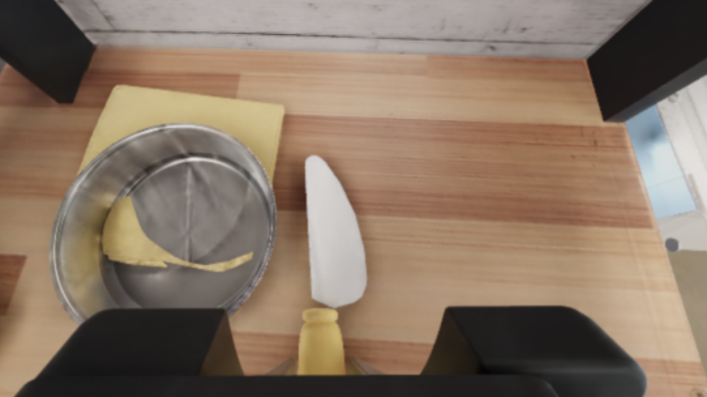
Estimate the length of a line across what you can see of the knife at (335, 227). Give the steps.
Real size ≈ 6.4 cm
Opposite edges: (333, 173), (340, 306)
Size in the image = √((340 − 333)² + (306 − 173)²) = 133 px
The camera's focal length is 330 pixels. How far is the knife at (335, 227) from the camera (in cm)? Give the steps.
Depth = focal length × real size ÷ size in the image = 330 × 6.4 ÷ 133 = 15.9 cm
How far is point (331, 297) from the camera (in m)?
0.148
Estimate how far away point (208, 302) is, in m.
0.162
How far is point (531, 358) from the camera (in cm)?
3.9
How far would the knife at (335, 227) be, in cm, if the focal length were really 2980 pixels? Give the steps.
Depth = focal length × real size ÷ size in the image = 2980 × 6.4 ÷ 133 = 143.4 cm
